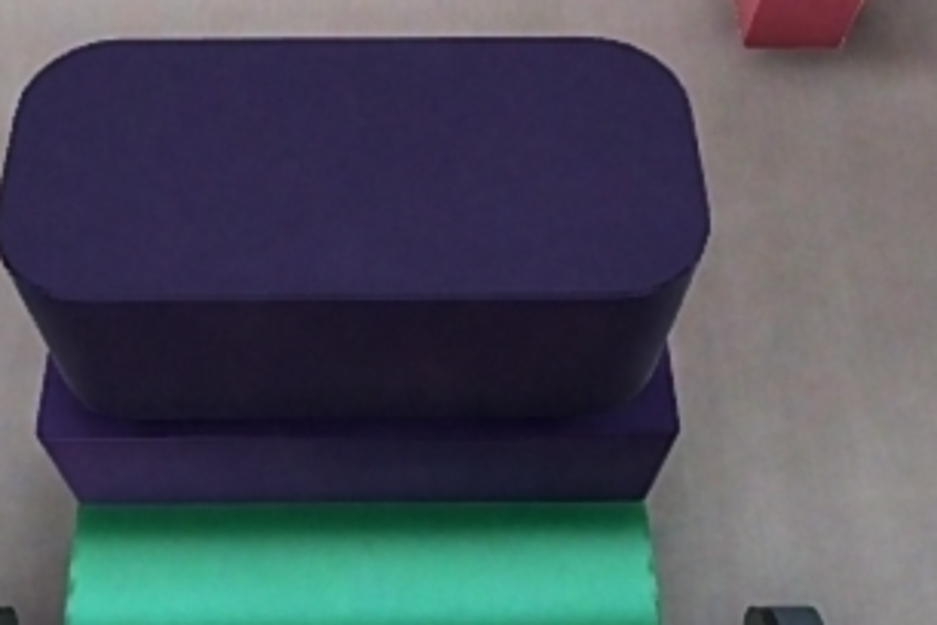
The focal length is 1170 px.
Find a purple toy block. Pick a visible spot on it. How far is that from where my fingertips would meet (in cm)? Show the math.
Where the fingertips would meet: pixel (381, 622), depth: about 14.5 cm
Purple toy block: pixel (463, 271), depth: about 9.4 cm
Ahead = object depth - fingertip depth = 9.4 - 14.5 = -5.1 cm
Right of the fingertips: about 0.7 cm
Down from the fingertips: about -4.2 cm
Straight-line distance = sqrt(ahead^2 + right^2 + down^2) = sqrt((-5.1)^2 + 0.7^2 + (-4.2)^2) = 6.6 cm
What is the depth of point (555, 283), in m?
0.09
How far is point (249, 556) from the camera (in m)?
0.12
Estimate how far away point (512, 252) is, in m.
0.10
